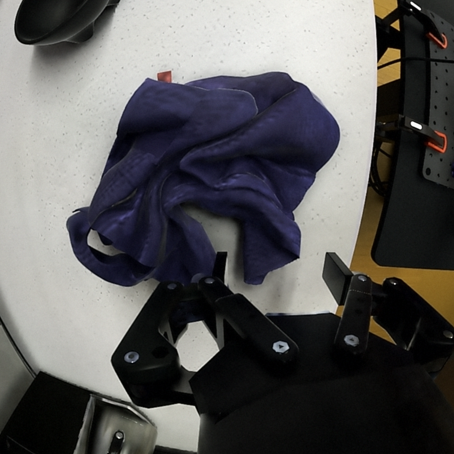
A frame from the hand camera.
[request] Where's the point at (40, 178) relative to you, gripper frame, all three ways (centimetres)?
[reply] 26.4 centimetres left, 6.9 centimetres up, 6.4 centimetres forward
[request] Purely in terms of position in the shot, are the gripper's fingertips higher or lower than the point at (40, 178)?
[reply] lower
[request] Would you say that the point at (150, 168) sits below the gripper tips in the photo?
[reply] no
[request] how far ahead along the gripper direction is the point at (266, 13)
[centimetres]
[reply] roughly 6.3 centimetres
